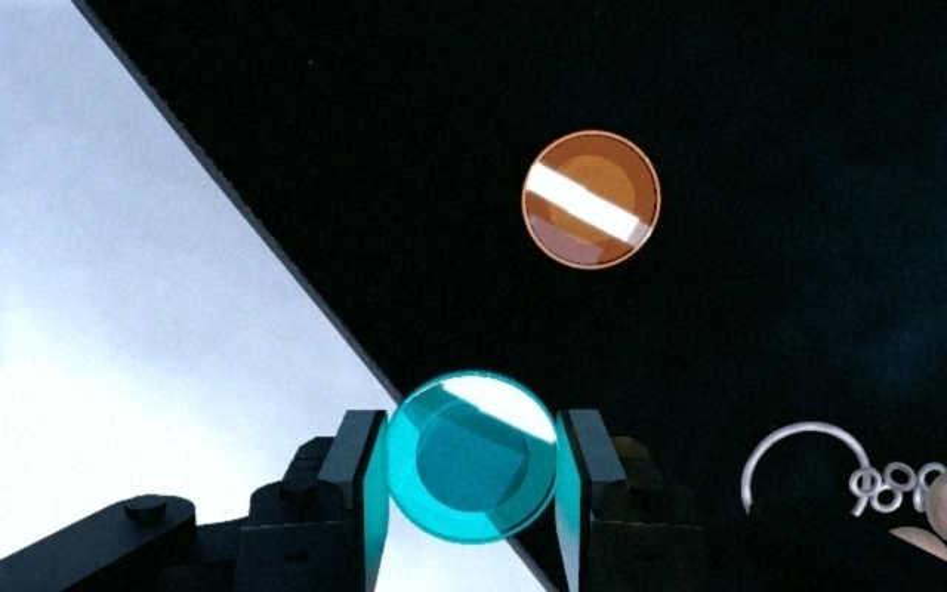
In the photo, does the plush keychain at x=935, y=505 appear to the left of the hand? No
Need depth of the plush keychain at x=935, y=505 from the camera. 0.237 m from the camera.
